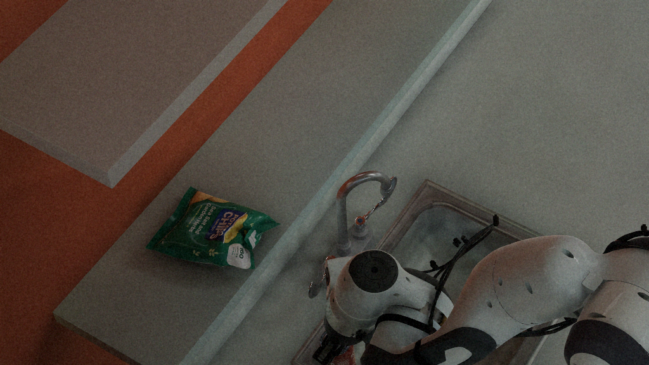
**Question:** What's the camera's distance to the green chip packet at (210, 237)? Round it. Don't use digits.
**Answer:** five feet

**Question:** the camera and the faucet spout at (345, 188) more than 3 feet apart? Yes or no?
**Answer:** yes

**Question:** How far back from the lens is the faucet handle at (362, 224)? Round it. Don't use digits.
**Answer:** seven feet

**Question:** From where this photo was taken, how far away is the surface at (294, 52)? Round it. Don't use digits.
**Answer:** six feet

**Question:** Which is at a greater distance from the camera, the surface at (332, 329) or the surface at (471, 233)?
**Answer:** the surface at (471, 233)

**Question:** Compute the depth of the surface at (46, 95) in camera coordinates. Round it. Don't use digits.
**Answer:** four feet

